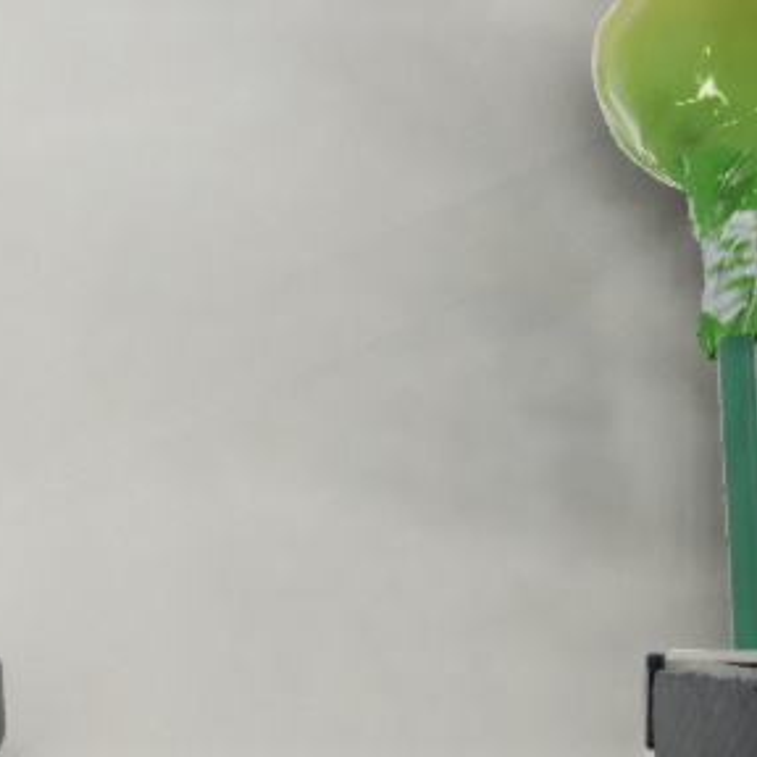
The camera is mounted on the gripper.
In image space, the end effector points at the green lollipop @ column 711, row 135 after moving up.
Centering the claw on point column 216, row 3 means moving it 2.0 centimetres left and 4.5 centimetres up.
The fingertips would draw level with the green lollipop @ column 711, row 135 after a forward move of 6.4 centimetres.
